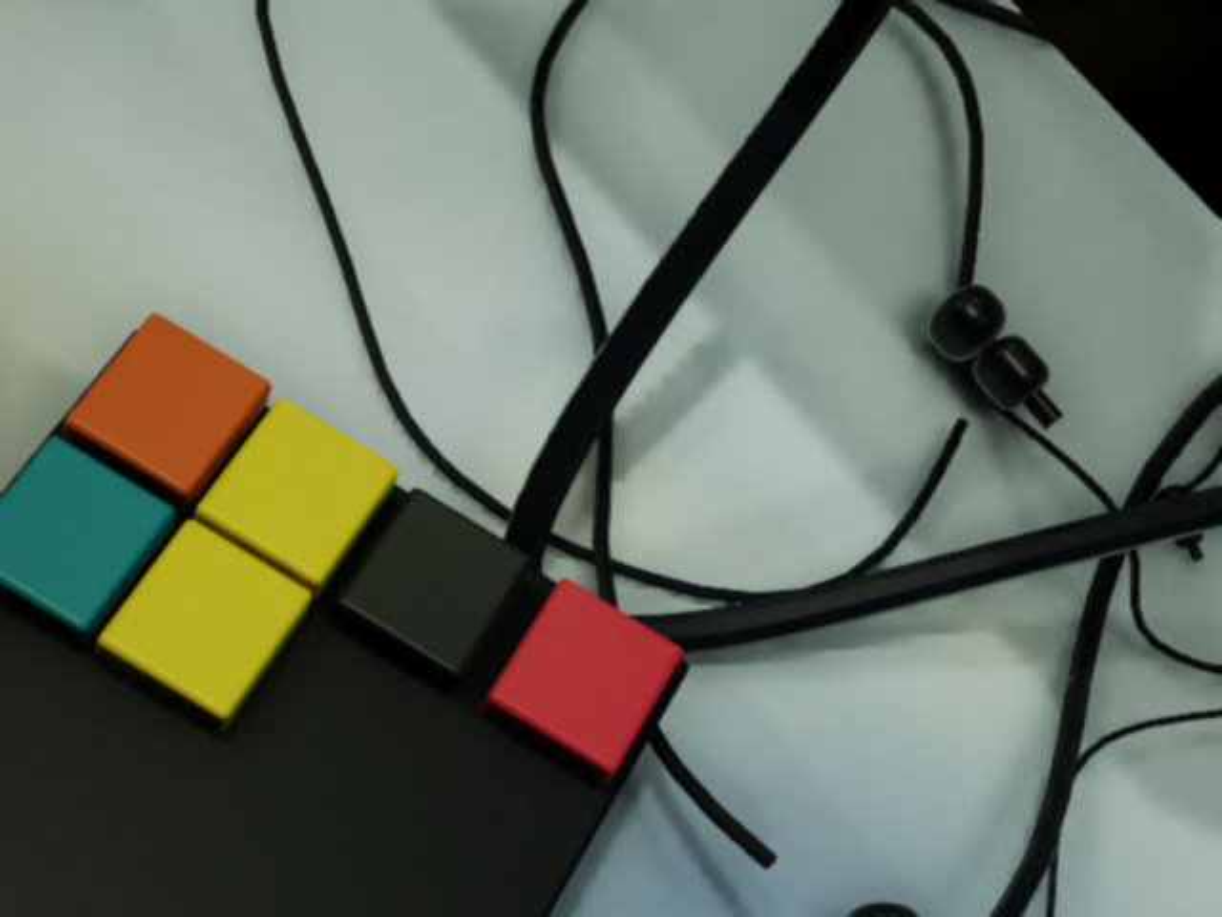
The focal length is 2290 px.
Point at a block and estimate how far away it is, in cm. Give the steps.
Location: (230, 639)
Edge pixels: (154, 694), (250, 555)
Apparent size = sqrt((250 - 154)^2 + (694 - 555)^2) = 169 px
Actual size: about 2.1 cm
Depth = focal length * actual size / apparent size = 2290 * 2.1 / 169 = 28.5 cm
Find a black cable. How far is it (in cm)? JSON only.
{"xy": [865, 21], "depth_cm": 31.3}
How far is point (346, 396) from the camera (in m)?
0.338
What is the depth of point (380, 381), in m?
0.338
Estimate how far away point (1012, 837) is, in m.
0.331
